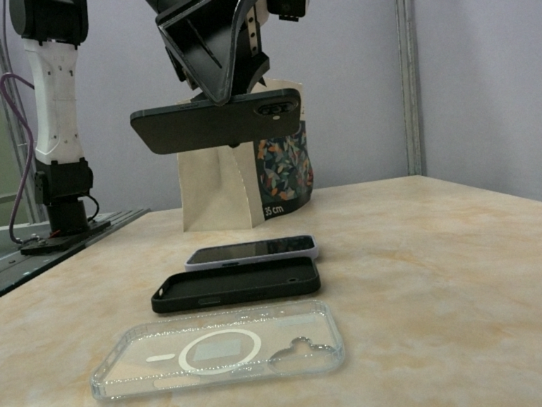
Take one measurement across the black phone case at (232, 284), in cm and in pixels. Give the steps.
Physical size ≈ 15.7 cm
Opposite edges: (153, 295), (318, 273)
Size in the image = √((318 - 153)² + (295 - 273)²) = 166 px
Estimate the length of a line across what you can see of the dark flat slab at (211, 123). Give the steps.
Physical size ≈ 14.6 cm
Opposite edges: (137, 134), (300, 110)
Size in the image = √((300 - 137)² + (134 - 110)²) = 165 px
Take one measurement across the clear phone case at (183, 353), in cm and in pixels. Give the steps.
Physical size ≈ 15.6 cm
Opposite edges: (98, 365), (339, 333)
Size in the image = √((339 - 98)² + (365 - 333)²) = 243 px
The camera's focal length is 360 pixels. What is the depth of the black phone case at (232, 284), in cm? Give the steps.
Depth = focal length × physical size / size in the image = 360 × 15.7 / 166 = 34.0 cm
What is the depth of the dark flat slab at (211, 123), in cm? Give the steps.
Depth = focal length × physical size / size in the image = 360 × 14.6 / 165 = 31.9 cm
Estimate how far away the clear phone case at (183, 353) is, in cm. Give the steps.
Depth = focal length × physical size / size in the image = 360 × 15.6 / 243 = 23.1 cm
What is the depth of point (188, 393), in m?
0.21
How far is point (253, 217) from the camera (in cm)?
60.7
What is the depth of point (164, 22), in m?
0.30
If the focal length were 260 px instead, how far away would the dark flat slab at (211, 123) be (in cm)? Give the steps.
Depth = focal length × physical size / size in the image = 260 × 14.6 / 165 = 23.0 cm
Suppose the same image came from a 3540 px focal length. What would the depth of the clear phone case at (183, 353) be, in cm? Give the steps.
Depth = focal length × physical size / size in the image = 3540 × 15.6 / 243 = 227.3 cm
